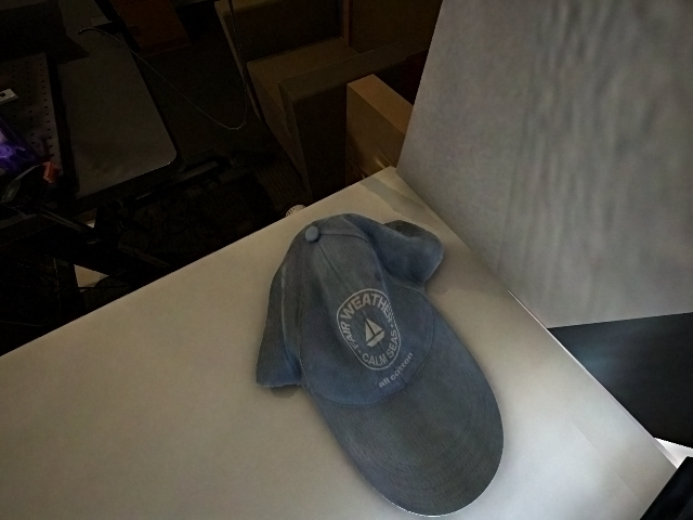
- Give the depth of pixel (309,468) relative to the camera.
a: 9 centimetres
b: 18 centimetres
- b
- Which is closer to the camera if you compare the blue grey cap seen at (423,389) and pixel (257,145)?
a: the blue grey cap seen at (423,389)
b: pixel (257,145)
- a
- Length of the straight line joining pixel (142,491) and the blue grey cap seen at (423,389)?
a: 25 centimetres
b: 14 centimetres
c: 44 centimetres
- a
